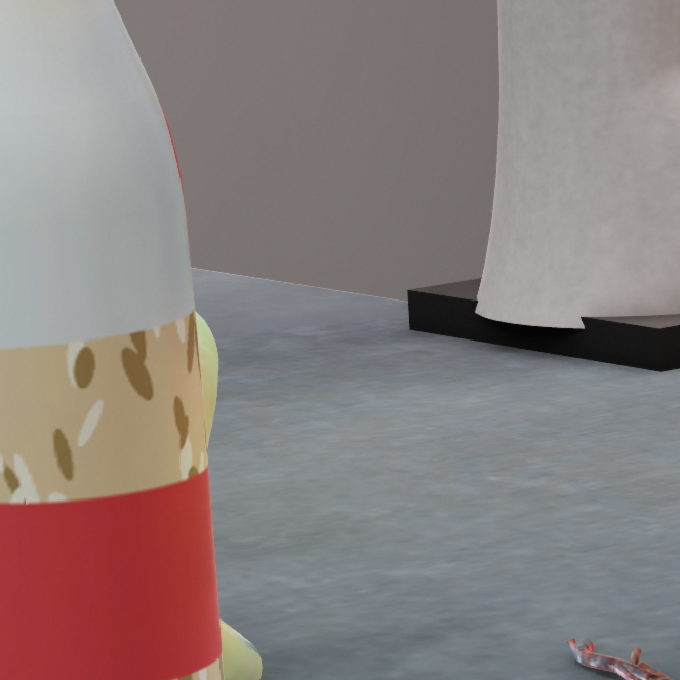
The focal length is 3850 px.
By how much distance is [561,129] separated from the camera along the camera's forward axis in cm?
155.5

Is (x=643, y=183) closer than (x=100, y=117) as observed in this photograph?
No

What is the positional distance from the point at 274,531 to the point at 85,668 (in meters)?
0.539

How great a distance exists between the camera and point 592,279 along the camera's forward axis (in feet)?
5.083

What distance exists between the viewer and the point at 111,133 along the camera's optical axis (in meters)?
0.711

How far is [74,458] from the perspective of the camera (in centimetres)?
71.3

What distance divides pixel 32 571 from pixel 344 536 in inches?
20.90

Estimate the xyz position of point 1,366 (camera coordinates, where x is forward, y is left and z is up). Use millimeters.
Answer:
(711, 63, -5)

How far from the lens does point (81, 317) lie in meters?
0.710

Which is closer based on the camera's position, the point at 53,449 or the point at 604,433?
the point at 53,449

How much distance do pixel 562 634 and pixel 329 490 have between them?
23.4cm

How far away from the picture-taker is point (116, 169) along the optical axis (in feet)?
2.333

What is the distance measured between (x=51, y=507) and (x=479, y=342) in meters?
0.901

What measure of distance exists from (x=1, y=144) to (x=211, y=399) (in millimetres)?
326

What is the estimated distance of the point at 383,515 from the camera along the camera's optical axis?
1.274 m

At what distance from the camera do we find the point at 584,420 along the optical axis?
4.662ft

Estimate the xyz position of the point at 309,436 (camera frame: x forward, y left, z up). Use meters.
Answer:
(1.421, 0.011, -0.036)

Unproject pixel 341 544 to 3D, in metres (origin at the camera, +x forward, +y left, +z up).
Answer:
(1.234, 0.000, -0.065)

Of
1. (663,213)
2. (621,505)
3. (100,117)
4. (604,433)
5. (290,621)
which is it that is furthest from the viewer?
(663,213)

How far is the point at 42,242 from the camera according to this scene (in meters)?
0.707

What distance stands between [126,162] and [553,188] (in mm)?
856

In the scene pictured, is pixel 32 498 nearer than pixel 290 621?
Yes

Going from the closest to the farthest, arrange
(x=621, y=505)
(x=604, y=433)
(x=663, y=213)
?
(x=621, y=505)
(x=604, y=433)
(x=663, y=213)
